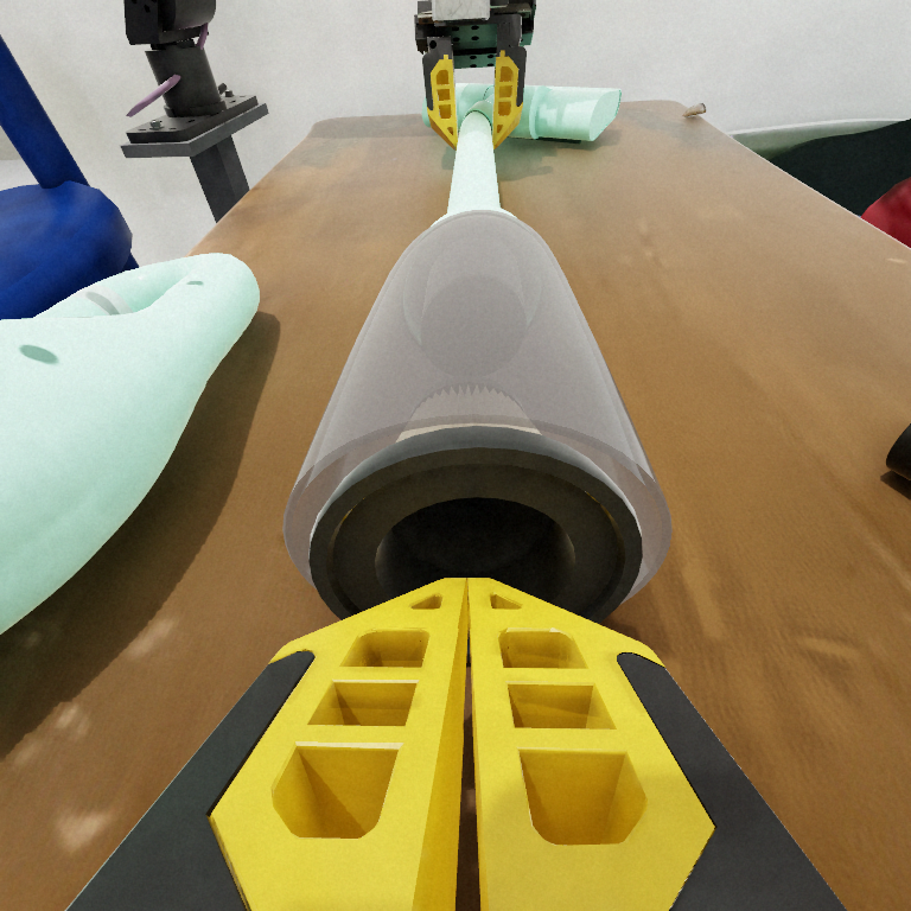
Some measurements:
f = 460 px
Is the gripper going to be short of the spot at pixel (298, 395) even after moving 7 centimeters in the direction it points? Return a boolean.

True

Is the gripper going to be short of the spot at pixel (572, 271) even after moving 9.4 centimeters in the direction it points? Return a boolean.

True

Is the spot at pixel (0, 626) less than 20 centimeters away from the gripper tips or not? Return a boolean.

True

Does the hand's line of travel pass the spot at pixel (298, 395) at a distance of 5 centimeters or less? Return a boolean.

False

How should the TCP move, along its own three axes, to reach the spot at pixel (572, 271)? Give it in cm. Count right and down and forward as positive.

6.1, -3.1, 23.5

